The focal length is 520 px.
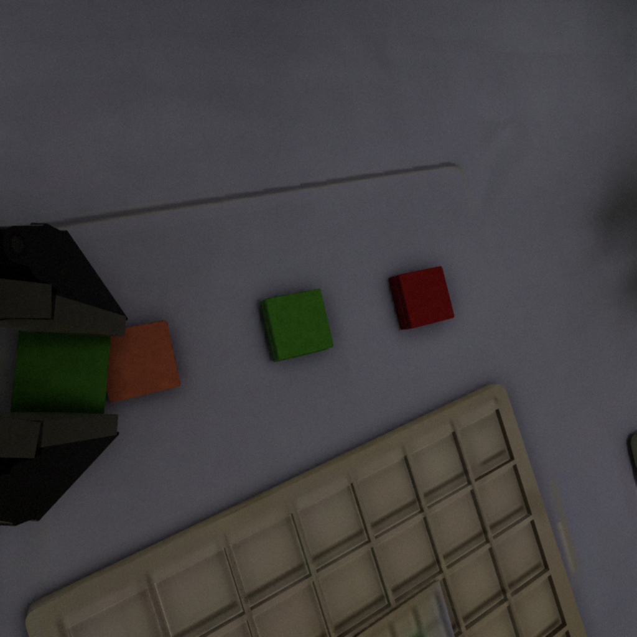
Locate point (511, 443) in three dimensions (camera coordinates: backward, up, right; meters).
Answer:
(-0.258, -0.062, 0.095)

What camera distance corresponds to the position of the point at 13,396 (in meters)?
0.154

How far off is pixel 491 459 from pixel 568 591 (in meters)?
0.079

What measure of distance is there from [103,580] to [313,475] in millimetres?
83

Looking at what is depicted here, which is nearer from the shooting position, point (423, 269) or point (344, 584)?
point (344, 584)

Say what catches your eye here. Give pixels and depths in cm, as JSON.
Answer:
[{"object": "green square tile", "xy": [303, 336], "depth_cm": 21.8}, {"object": "red square tile", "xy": [432, 297], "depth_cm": 24.7}]

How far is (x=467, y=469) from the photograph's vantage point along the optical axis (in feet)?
0.804

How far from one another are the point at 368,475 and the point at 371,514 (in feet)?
0.054

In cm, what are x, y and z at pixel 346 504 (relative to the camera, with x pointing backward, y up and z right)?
(-22.1, -7.8, 1.2)

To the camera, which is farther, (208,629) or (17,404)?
(208,629)

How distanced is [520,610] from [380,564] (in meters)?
0.085

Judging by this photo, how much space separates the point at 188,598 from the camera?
7.51 inches

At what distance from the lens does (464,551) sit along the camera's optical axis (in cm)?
24.2

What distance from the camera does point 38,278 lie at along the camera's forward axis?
119 millimetres

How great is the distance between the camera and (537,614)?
0.835 feet

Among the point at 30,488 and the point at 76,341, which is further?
the point at 76,341

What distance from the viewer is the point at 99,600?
177mm

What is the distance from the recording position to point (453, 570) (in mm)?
235
